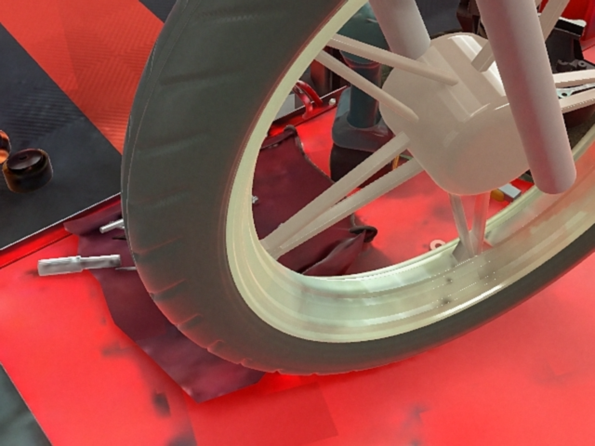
Please identify which of the motorcycle wheel at (292, 317) and the silver stepped rod at (104, 261) is nearest the camera.
(A) the motorcycle wheel (B) the silver stepped rod
Answer: A
Which one's nearer, the surface at (495, 257) or the surface at (587, 129)?
(A) the surface at (495, 257) (B) the surface at (587, 129)
Answer: A
If I'm looking through this camera, how far away is the surface at (240, 311)?
(A) 48.1 cm (B) 77.7 cm (C) 18.4 cm (D) 29.7 cm
Answer: B
What distance separates the surface at (550, 249) from the motorcycle wheel at (292, 317)?
(A) 61.6 cm (B) 133.3 cm (C) 28.5 cm
Answer: C
What distance is the surface at (386, 188) from the camera at?
(A) 82.6 cm (B) 126.6 cm
Answer: A
Any idea how far the silver stepped rod at (104, 261) is from the surface at (454, 326)?
(A) 22.6 cm (B) 62.2 cm (C) 37.5 cm (D) 103.3 cm
Answer: C
